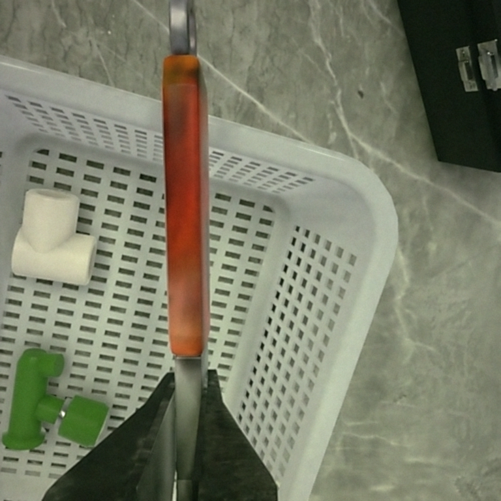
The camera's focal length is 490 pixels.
Distance, please: fingertips to the white pipe fitting at 71,259.
a: 3.9 inches
b: 6.2 inches
b: 6.2 inches

how much to move the arm left or right and up or down so it lines up with the green pipe fitting at 28,409
a: left 5.3 inches, down 3.3 inches
b: right 5.3 inches, down 3.3 inches
c: left 5.3 inches, up 3.3 inches
d: right 5.3 inches, up 3.3 inches
a: left 5.3 inches, down 3.3 inches

How far apart are the fingertips and the white plastic basket at 338,188?
a: 7.7 inches
b: 5.5 inches
b: 5.5 inches

How much approach distance remains between the fingertips and the green pipe fitting at 28,409?
a: 11.1 inches
b: 50.8 inches
c: 23.8 inches
d: 5.2 inches
d: 5.2 inches

